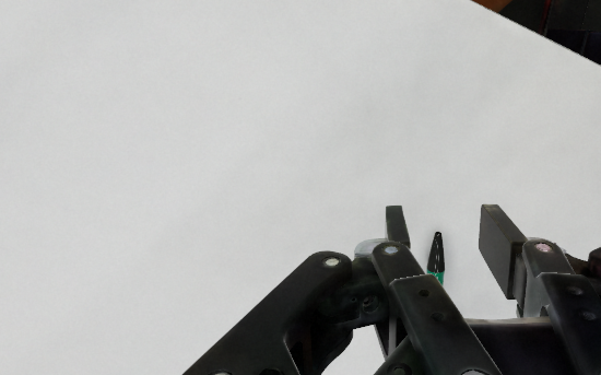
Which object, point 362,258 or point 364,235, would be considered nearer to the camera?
point 362,258

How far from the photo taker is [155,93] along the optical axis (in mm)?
201

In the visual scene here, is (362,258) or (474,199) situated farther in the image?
(474,199)

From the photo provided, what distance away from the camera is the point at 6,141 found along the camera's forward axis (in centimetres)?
21.8

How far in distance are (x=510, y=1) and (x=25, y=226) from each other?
32.65 inches

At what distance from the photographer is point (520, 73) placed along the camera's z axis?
17.6cm

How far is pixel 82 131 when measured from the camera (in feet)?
0.697

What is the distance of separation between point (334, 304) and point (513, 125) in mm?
141

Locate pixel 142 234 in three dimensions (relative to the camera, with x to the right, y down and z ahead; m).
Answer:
(-0.078, 0.023, 0.235)

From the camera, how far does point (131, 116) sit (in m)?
0.207

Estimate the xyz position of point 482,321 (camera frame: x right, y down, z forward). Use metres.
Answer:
(0.045, 0.032, 0.092)

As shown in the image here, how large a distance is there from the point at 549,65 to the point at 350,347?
0.205m

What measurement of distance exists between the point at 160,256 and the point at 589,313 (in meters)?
0.210

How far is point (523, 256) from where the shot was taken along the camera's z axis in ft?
0.376

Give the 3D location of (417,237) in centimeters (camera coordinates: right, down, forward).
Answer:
(7.1, 2.9, 22.2)

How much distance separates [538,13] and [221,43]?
0.791 metres

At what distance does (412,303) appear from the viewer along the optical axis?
8.9 cm

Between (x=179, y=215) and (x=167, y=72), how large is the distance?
7.5 centimetres

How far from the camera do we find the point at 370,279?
0.386 ft

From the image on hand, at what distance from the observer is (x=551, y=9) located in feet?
2.029
